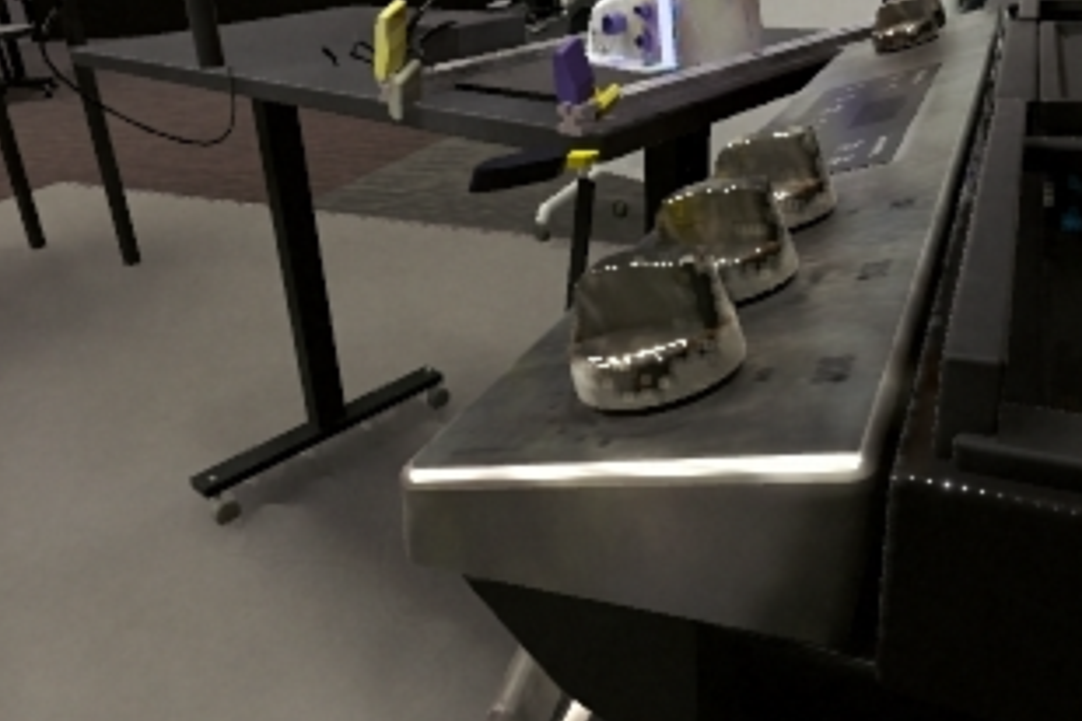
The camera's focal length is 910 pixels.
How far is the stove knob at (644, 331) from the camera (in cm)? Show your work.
True size ≈ 4.8 cm
Edge pixels: (568, 357), (731, 302)
Size in the image = √((731 − 568)² + (357 − 302)²) = 172 px
Distance = focal length × true size ÷ size in the image = 910 × 4.8 ÷ 172 = 25.4 cm
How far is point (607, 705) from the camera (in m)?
0.255
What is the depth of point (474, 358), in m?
2.280
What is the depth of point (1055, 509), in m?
0.174
